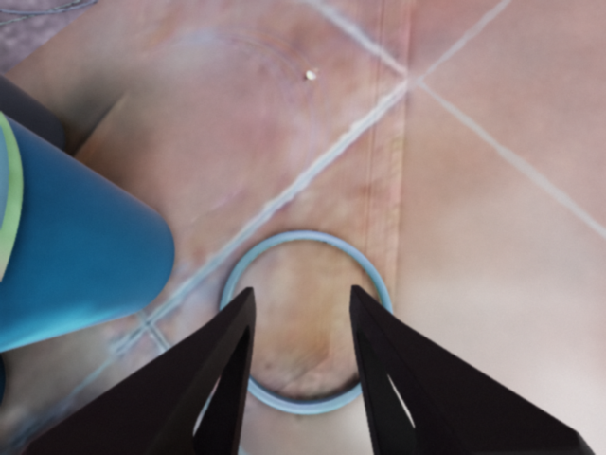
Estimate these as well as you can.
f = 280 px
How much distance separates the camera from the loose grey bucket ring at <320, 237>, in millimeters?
439 millimeters.

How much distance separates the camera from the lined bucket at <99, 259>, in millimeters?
292 millimeters.

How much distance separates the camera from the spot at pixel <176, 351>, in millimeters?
66 millimeters.

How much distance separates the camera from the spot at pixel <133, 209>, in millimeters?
369 millimeters.

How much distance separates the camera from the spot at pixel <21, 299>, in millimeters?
223 millimeters.

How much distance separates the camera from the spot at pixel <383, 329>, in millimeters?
75 millimeters.

